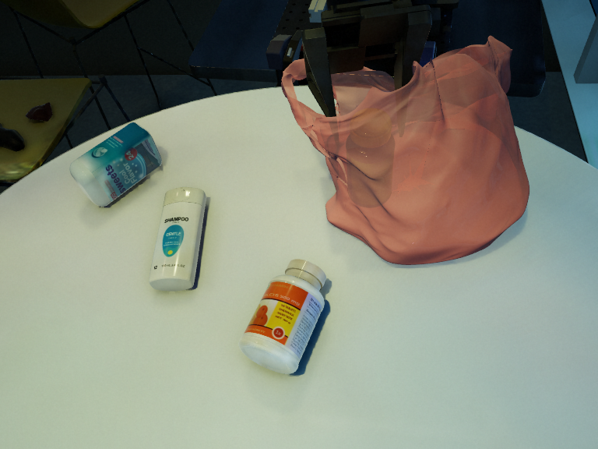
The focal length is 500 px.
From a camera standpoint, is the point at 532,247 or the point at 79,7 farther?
the point at 79,7

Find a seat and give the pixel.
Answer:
(83, 18)

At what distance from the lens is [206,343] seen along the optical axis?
0.485 metres

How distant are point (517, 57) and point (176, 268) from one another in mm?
643

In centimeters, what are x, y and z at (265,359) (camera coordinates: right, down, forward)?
(-3.0, 12.1, 44.6)

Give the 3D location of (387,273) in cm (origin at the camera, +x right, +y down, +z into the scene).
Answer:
(9.0, 5.0, 51.0)

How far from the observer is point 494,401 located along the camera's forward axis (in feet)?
1.399

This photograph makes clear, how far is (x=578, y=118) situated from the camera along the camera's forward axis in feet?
6.771

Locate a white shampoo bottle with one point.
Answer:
(170,263)

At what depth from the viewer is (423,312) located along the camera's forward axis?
48.1 cm

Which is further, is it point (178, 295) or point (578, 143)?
point (578, 143)

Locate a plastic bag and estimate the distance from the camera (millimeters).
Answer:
(406, 182), 452 millimeters

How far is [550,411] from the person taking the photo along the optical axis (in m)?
0.418

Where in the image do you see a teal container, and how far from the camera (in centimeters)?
[96,169], 56.0 centimeters

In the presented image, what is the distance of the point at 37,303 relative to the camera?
0.532m

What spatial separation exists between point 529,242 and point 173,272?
36.6cm

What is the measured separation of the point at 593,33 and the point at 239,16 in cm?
172.3

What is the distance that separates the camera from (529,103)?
216.7cm

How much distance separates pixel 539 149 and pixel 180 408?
1.588 feet

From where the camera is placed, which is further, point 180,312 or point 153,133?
point 153,133

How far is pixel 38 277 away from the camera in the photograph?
0.552 meters
